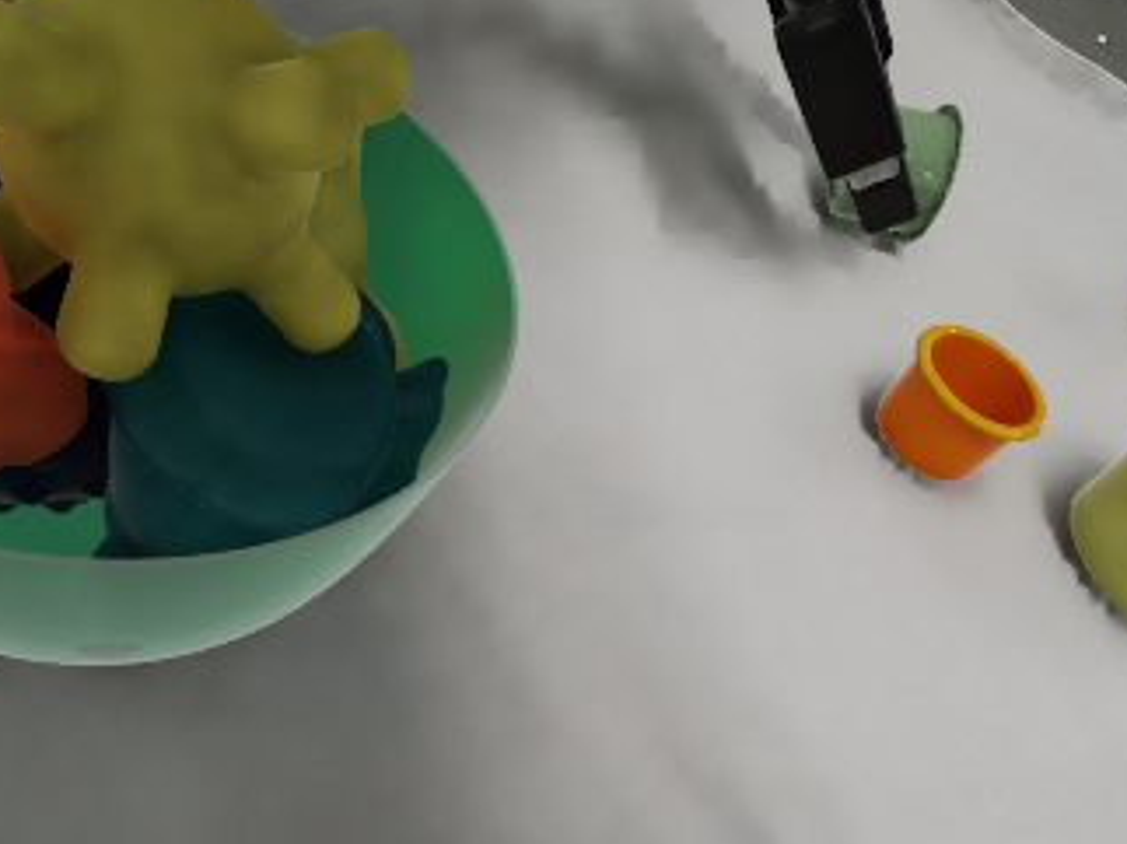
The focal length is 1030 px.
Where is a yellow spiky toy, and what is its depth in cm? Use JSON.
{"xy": [208, 166], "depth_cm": 13.7}
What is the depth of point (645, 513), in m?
0.303
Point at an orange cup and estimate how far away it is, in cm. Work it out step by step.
Position in the image: (981, 407)
Opposite edges: (903, 460), (1010, 352)
Size in the image = sqrt((1010 - 903)**2 + (460 - 352)**2) = 152 px
Actual size ~ 5.4 cm
Depth = focal length * actual size / size in the image = 1030 * 5.4 / 152 = 36.6 cm
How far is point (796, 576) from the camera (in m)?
0.310
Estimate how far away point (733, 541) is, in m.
0.309
